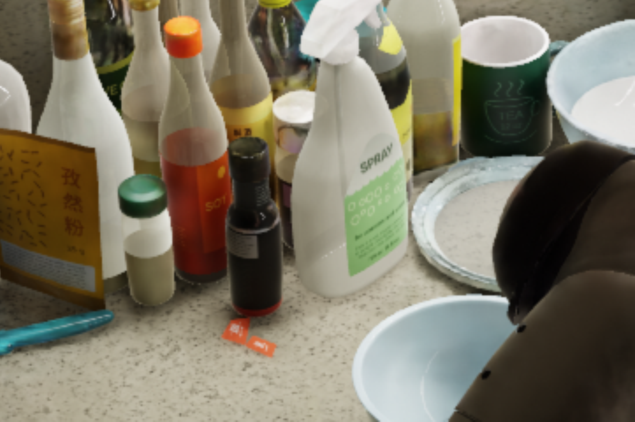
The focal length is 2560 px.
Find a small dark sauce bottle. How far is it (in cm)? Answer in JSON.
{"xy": [259, 220], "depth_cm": 210.5}
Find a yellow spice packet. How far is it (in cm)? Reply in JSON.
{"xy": [44, 199], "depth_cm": 214.4}
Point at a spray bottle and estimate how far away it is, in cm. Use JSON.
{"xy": [372, 211], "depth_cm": 214.1}
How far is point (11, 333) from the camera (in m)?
2.15
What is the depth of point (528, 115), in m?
2.29
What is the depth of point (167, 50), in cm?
209.2
